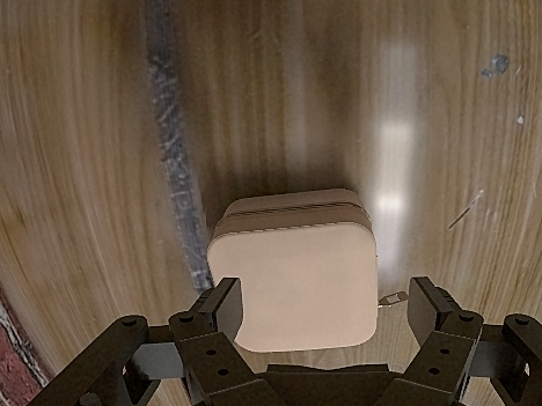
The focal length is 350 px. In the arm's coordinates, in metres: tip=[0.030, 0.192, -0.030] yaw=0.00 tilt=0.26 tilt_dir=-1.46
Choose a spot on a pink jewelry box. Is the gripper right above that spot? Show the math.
Pink jewelry box: pixel (272, 243)
Going straight down, the gripper lands at: (322, 247)
Error right in the image ≈ -0.026 m
Error up in the image ≈ 0.003 m
Image right, in the arm's axes = (cos(yaw), sin(yaw)) = (cos(0.00), sin(0.00)) = (1.000, 0.000)
Image up, in the arm's axes = (-sin(yaw), cos(yaw)) = (0.000, 1.000)
Move = error right × image right + error up × image up = -0.026 × (1.000, 0.000) + 0.003 × (0.000, 1.000) = (-0.026, 0.003) m
Target = tip + move = (0.030, 0.192) + (-0.026, 0.003) = (0.004, 0.195) m
Distance to move = √((-0.026)² + 0.003²) = 0.026 m
Lined up (within 0.02 m)? 0.026 ≥ 0.02, so no
